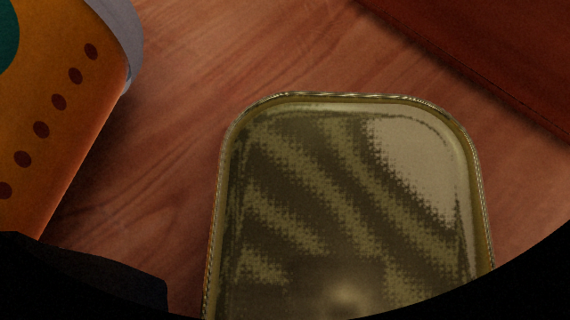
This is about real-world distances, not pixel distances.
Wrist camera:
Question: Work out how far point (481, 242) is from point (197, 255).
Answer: About 8.2 centimeters

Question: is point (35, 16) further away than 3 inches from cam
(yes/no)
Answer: Yes

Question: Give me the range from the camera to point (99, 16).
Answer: About 12.8 centimeters

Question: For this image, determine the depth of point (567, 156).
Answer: About 16.1 centimeters

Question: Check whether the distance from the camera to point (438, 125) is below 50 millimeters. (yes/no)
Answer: No

